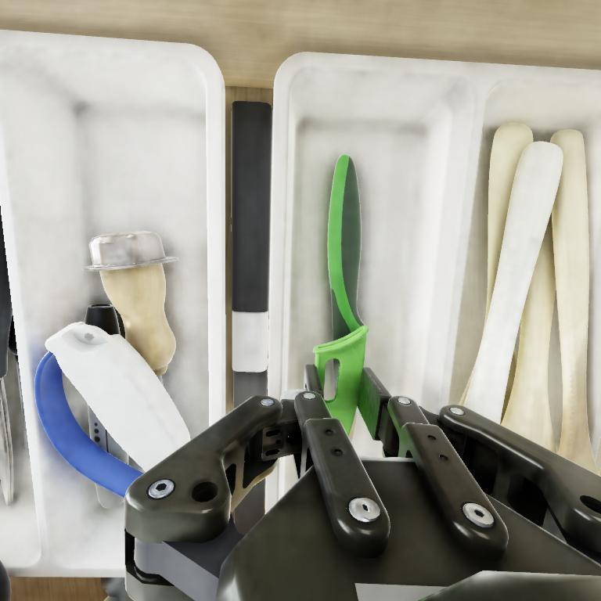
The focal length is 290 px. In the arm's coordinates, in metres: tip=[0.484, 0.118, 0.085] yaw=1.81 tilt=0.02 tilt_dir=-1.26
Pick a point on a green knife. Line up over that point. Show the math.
Green knife: at (343, 266)
Spot straight below the gripper: (329, 360)
Gap right in the picture ≈ 0.002 m
Gap up in the picture ≈ 0.065 m
Picture right, in the arm's axes = (cos(yaw), sin(yaw)) = (cos(1.81), sin(1.81)) = (-0.237, 0.972)
Picture up, in the arm's axes = (-sin(yaw), cos(yaw)) = (-0.972, -0.237)
Move = gap right × picture right + gap up × picture up = 0.002 × (-0.237, 0.972) + 0.065 × (-0.972, -0.237) = (-0.064, -0.013) m
New position = tip + move = (0.484, 0.118) + (-0.064, -0.013) = (0.420, 0.105) m
Length of the move = √((-0.064)² + (-0.013)²) = 0.065 m
Already lined up (within 0.02 m)? 0.065 ≥ 0.02, so no
